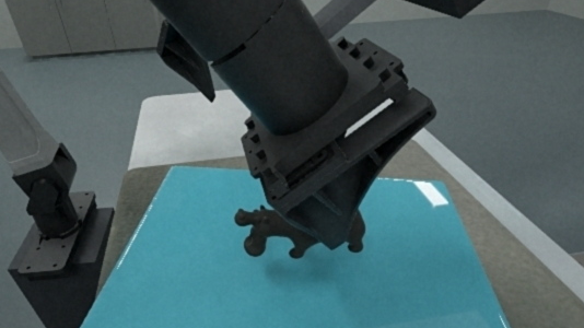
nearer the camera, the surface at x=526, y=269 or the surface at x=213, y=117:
surface at x=526, y=269
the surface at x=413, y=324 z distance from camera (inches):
10.1
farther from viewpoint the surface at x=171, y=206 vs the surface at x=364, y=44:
surface at x=171, y=206
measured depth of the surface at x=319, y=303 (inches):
10.4
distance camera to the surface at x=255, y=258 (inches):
11.7
